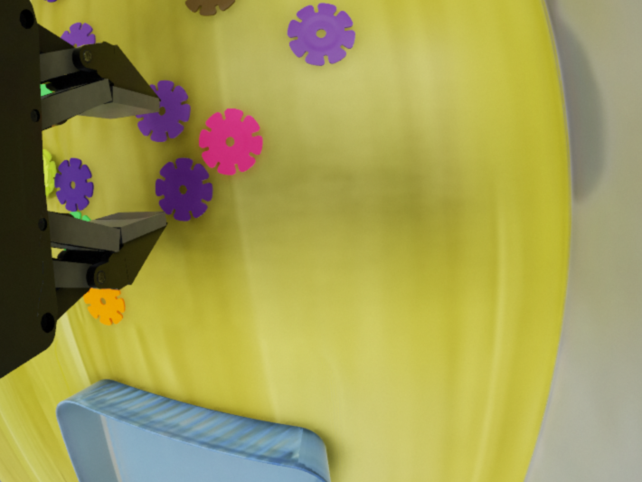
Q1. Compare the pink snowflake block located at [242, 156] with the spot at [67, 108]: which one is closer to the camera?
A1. The spot at [67, 108].

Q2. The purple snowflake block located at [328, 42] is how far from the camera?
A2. 6.1 inches.

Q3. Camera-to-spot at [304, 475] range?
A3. 8.4 inches.

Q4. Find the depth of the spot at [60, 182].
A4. 7.1 inches.

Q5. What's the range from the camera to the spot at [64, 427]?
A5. 7.2 inches.

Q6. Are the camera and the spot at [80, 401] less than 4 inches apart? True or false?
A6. False.

